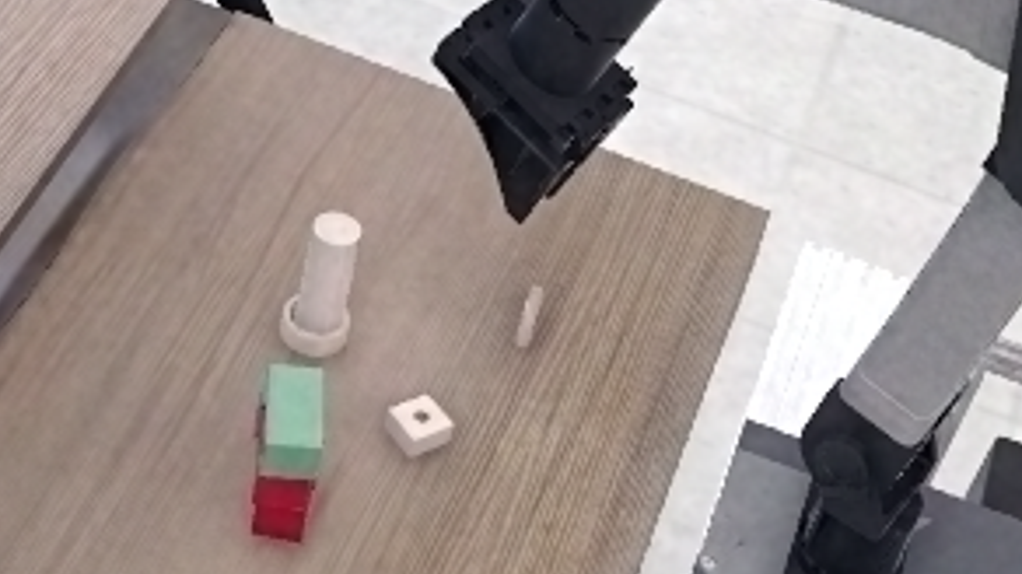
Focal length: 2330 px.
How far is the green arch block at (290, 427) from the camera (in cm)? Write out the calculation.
Actual size ≈ 6.7 cm
Endpoints: (290, 364), (290, 478)
Size in the image = 478 - 364 = 114 px
Depth = focal length * actual size / size in the image = 2330 * 6.7 / 114 = 136.9 cm
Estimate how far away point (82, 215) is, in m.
1.49
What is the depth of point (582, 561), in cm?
140.4
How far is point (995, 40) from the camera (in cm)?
116.6
